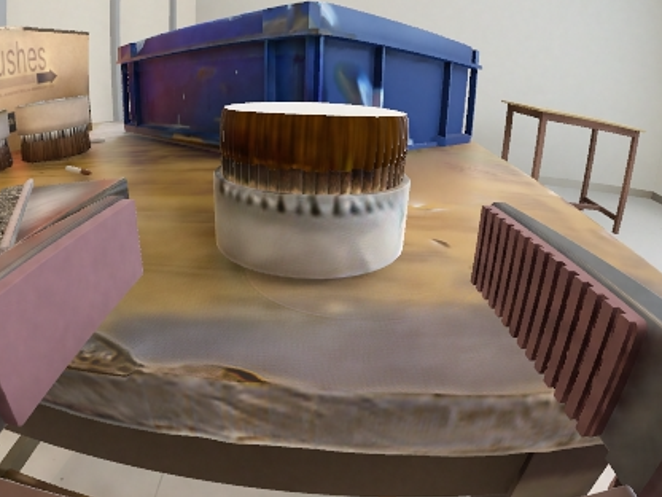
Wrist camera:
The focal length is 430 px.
checking depth order, the spot at (325, 270) or the spot at (99, 242) nearer the camera?
=> The spot at (99, 242).
What's the camera depth reading for the metal comb near (3, 217)? Report lengths in centimeters.
=> 17.0 centimeters.
Using depth, how far is the metal comb near (3, 217) from the spot at (85, 305)? Report lengths in centimeters.
=> 15.8 centimeters.
